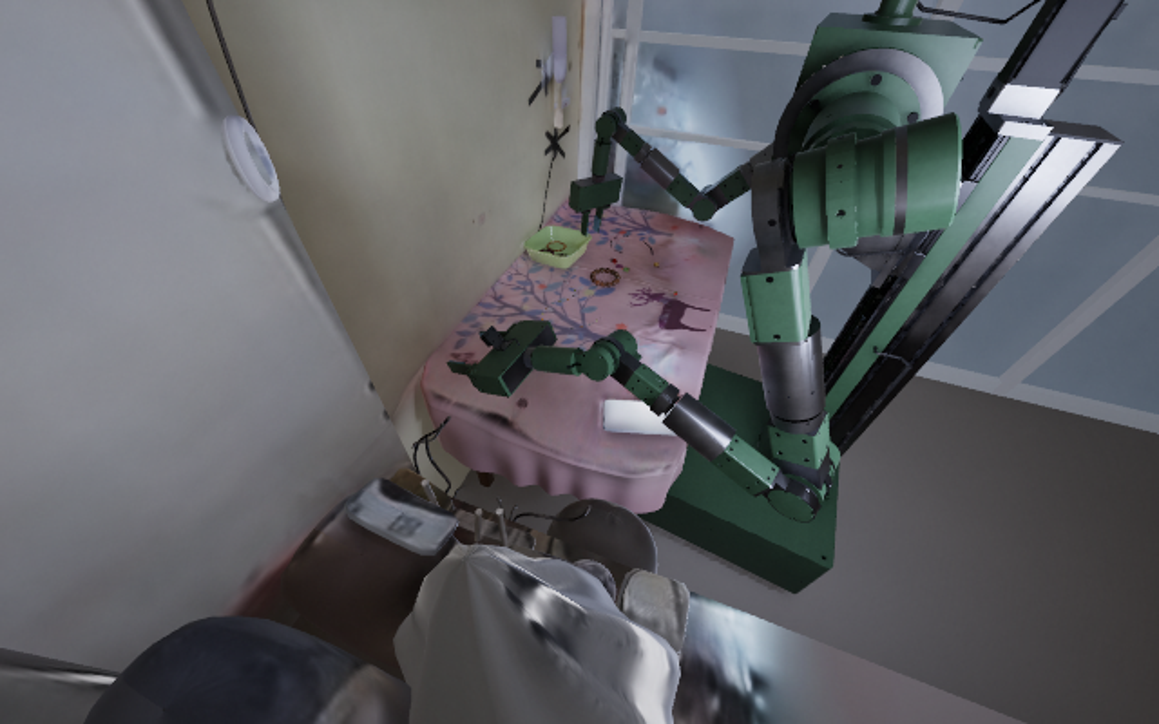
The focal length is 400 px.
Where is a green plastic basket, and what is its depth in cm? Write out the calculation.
Pixel: (544, 239)
Edges: (530, 238), (583, 253)
Apparent span = sqrt((583 - 530)^2 + (253 - 238)^2) = 55 px
Real span: about 18.0 cm
Distance from the camera = focal length * real span / apparent span = 400 * 18.0 / 55 = 130.9 cm
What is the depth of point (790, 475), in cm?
55.3
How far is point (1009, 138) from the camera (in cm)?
49.2
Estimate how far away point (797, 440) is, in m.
0.51
